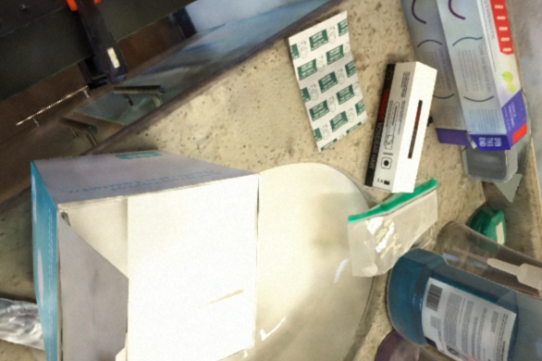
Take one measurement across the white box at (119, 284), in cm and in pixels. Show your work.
Physical size ≈ 13.9 cm
Endpoints: (34, 286), (256, 281)
Apparent size = √((256 − 34)² + (286 − 281)²) = 222 px
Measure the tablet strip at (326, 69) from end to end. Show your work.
Physical size ≈ 13.3 cm
Endpoints: (317, 24), (340, 138)
Apparent size = √((340 − 317)² + (138 − 24)²) = 116 px
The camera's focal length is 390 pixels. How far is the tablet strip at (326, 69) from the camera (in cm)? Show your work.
Depth = focal length × physical size ÷ apparent size = 390 × 13.3 ÷ 116 = 44.7 cm
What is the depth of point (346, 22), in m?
0.433
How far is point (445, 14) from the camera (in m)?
0.448
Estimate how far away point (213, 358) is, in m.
0.210
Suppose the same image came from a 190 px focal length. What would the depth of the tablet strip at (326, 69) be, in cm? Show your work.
Depth = focal length × physical size ÷ apparent size = 190 × 13.3 ÷ 116 = 21.8 cm
